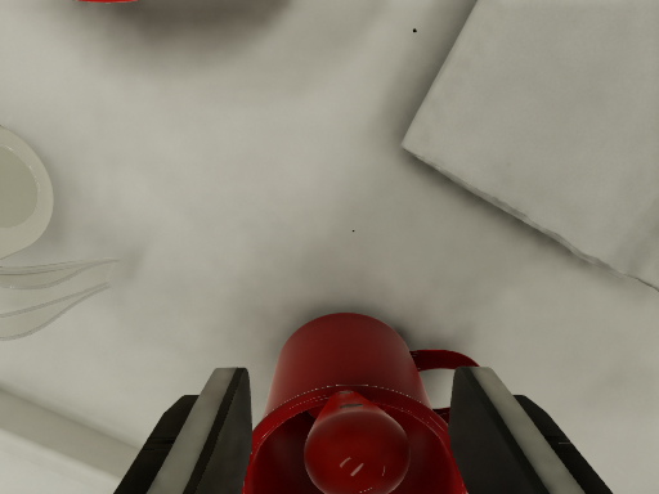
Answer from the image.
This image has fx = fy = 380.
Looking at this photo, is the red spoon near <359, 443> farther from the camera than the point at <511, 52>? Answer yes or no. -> No.
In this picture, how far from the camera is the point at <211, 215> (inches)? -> Approximately 7.8 in.
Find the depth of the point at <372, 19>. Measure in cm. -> Approximately 17.5 cm.
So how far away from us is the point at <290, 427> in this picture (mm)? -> Approximately 211 mm.
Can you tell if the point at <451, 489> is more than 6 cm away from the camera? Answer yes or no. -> Yes.
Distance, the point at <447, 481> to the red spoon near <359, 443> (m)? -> Approximately 0.125 m.
